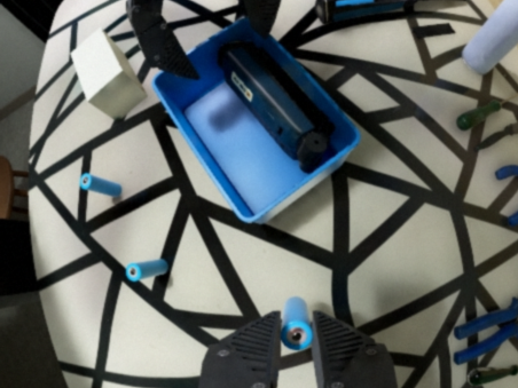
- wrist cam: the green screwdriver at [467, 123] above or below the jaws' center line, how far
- up by 0.171 meters
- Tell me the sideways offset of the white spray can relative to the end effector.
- right by 0.260 meters
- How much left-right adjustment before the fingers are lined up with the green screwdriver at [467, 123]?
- right by 0.222 meters
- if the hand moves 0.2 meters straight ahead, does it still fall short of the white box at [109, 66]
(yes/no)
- no
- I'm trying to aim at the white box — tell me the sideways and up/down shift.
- left by 0.226 meters, then up by 0.235 meters
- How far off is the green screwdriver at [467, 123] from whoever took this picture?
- 0.312 meters
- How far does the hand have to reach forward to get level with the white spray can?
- 0.060 meters
